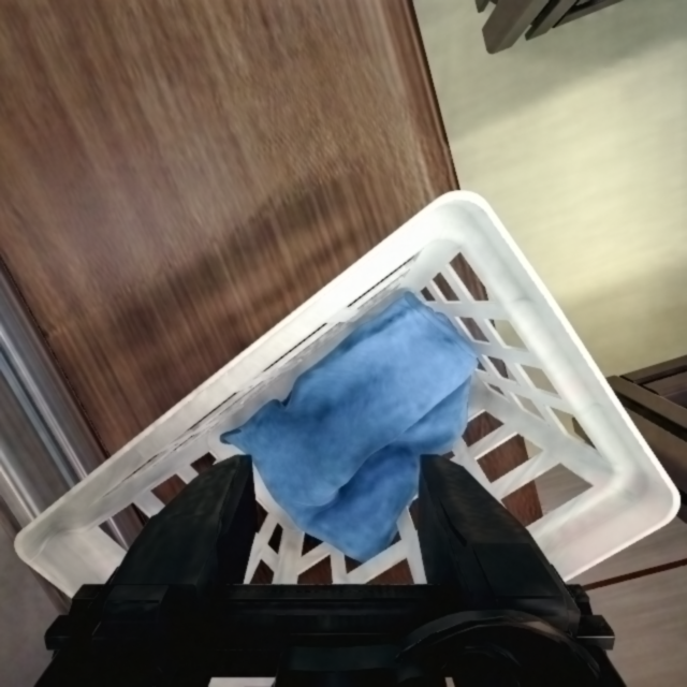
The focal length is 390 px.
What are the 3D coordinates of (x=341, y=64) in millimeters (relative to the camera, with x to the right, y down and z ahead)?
(-1, -94, 131)

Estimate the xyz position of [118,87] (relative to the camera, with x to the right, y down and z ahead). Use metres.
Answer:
(-0.077, -0.088, 0.133)

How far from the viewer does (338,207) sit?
0.142m

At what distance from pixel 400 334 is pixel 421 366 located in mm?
12

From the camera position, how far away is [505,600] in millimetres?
65

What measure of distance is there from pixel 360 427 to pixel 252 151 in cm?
10.3

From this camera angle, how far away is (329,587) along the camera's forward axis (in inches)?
2.99

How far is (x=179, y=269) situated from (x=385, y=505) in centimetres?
11.7

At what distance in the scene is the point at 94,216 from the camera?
144mm

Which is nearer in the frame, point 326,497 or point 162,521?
point 162,521

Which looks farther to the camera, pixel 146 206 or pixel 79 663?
pixel 146 206

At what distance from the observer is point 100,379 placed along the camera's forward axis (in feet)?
0.522

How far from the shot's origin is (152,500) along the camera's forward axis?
133 millimetres

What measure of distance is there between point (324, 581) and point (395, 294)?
0.137 metres

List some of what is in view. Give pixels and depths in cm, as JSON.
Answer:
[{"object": "white plastic basket", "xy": [615, 507], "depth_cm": 10.8}, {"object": "blue cloth", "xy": [310, 459], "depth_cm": 14.2}]

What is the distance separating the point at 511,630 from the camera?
2.23 inches

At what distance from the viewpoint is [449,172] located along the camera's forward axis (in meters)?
0.138
